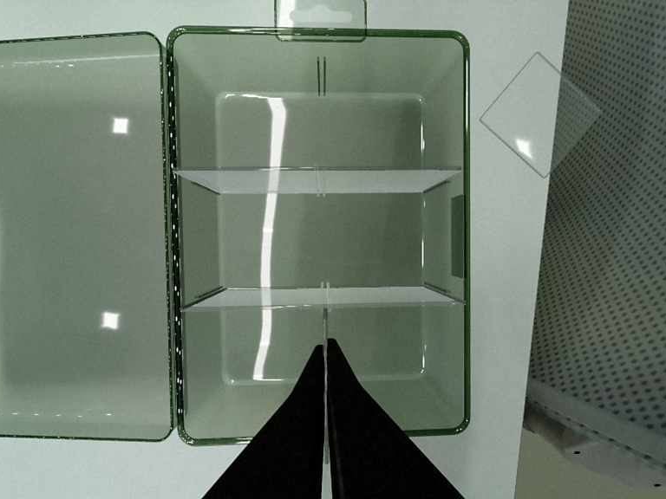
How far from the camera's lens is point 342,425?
0.190ft

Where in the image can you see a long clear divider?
(420, 295)

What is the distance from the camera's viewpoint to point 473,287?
0.17 meters

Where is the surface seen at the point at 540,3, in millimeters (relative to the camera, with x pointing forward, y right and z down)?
(163, 117, -139)

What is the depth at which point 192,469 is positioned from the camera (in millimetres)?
163

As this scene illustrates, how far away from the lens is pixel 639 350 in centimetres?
15.9

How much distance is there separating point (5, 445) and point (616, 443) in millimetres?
315

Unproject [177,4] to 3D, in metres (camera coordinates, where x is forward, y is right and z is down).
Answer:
(0.157, -0.083, -0.130)

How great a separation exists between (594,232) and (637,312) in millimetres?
78

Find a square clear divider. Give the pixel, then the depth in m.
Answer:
(532, 111), 0.162 m

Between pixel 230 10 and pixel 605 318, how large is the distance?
0.29m

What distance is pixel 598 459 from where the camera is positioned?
21.97 inches

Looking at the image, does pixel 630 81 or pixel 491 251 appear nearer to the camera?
pixel 491 251

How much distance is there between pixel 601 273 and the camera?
0.20 meters

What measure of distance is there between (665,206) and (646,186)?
0.02 m

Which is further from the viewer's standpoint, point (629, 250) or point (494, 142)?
point (629, 250)

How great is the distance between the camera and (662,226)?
18.6 centimetres

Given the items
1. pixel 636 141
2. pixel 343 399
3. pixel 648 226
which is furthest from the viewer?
pixel 636 141

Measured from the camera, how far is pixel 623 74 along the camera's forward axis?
0.775 ft
